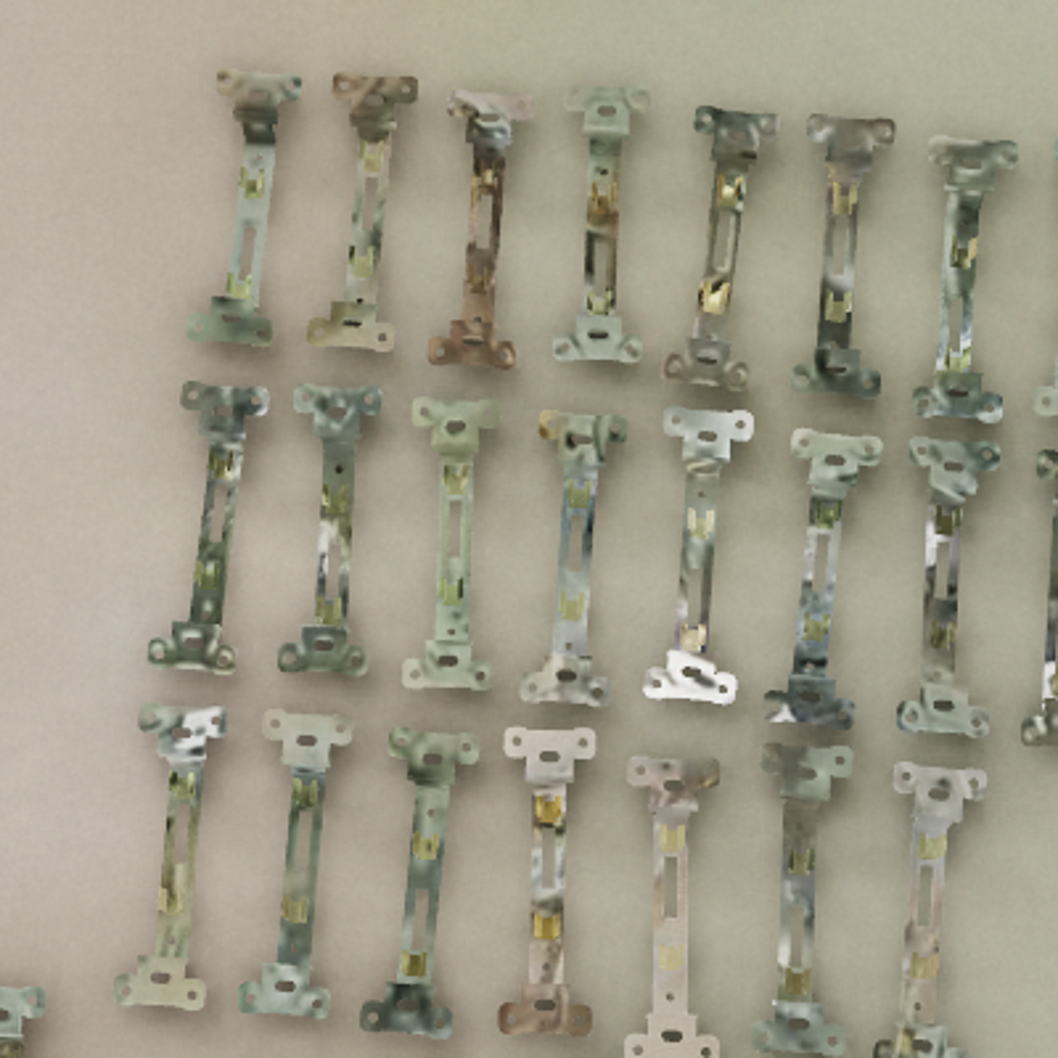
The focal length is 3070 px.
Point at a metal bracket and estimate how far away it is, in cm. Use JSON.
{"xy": [958, 152], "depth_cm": 107.2}
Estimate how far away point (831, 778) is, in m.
1.045
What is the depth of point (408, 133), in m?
1.113
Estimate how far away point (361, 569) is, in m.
1.074
